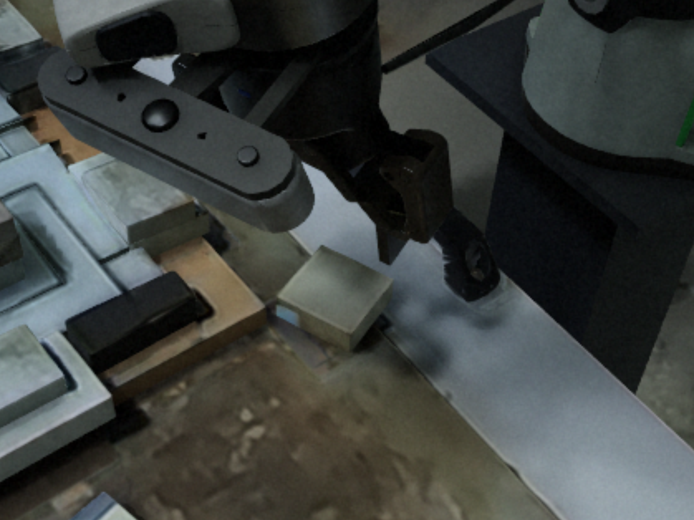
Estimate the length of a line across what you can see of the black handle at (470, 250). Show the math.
Actual size ≈ 3.1 cm
Endpoints: (442, 262), (488, 244)
Apparent size = sqrt((488 - 442)^2 + (262 - 244)^2) = 49 px
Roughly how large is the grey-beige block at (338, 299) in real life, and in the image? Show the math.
Actual size ≈ 5.5 cm
Endpoints: (293, 276), (375, 318)
Apparent size = sqrt((375 - 293)^2 + (318 - 276)^2) = 92 px
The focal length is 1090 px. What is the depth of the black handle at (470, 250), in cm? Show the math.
Depth = focal length * actual size / apparent size = 1090 * 3.1 / 49 = 69.0 cm
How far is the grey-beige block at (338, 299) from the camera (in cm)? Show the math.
Depth = focal length * actual size / apparent size = 1090 * 5.5 / 92 = 65.2 cm
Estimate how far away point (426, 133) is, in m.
0.51
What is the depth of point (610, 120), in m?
0.74
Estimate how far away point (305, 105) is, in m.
0.47
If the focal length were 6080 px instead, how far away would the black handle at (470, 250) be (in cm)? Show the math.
Depth = focal length * actual size / apparent size = 6080 * 3.1 / 49 = 384.7 cm
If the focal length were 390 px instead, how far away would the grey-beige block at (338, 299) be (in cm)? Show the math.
Depth = focal length * actual size / apparent size = 390 * 5.5 / 92 = 23.3 cm
